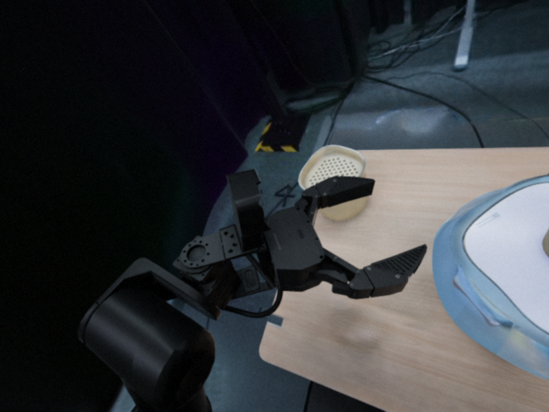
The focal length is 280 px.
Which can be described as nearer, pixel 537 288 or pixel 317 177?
pixel 537 288

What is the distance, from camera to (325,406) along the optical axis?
824 millimetres

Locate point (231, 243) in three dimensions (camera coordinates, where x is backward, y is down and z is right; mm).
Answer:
(-293, 39, -45)

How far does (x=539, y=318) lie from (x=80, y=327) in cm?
47.1

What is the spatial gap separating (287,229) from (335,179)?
11.0cm

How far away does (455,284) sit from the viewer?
336 mm

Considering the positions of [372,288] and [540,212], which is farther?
[540,212]

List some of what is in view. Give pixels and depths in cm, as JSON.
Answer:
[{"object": "perforated beige container", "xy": [356, 161], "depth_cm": 66.2}]

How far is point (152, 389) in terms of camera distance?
9.47 inches

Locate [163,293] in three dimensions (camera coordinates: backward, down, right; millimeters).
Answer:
(-361, 112, -142)

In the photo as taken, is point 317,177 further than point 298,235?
Yes

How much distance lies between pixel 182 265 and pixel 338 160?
0.50m

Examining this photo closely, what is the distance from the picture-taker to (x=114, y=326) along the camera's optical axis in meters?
0.27

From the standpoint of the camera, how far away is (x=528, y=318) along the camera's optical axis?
0.29 m

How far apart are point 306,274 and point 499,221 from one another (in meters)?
0.26

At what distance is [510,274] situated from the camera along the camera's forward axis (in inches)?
12.23

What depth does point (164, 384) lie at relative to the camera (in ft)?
0.79

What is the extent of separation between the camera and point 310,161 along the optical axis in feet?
2.28
